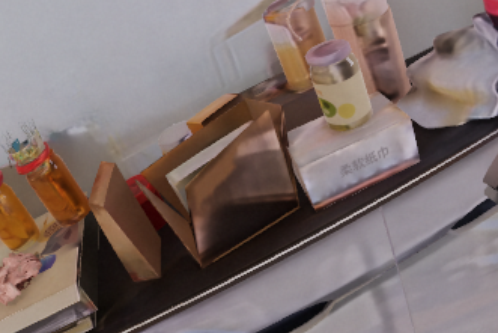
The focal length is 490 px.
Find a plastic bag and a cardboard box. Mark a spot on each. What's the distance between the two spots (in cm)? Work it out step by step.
Plastic bag: pixel (450, 85), depth ≈ 72.5 cm
Cardboard box: pixel (245, 192), depth ≈ 70.3 cm
Difference across the image ≈ 35.9 cm
Depth difference = 72.5 - 70.3 = 2.2 cm
Straight-line distance = √(difference across the image² + depth difference²) = √(35.9² + 2.2²) = 36.0 cm
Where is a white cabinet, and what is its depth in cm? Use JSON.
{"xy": [312, 287], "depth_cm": 73.1}
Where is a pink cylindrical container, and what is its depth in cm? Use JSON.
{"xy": [367, 6], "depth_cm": 72.5}
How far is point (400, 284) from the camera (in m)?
0.79
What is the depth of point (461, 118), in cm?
74.9
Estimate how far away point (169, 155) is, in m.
0.73
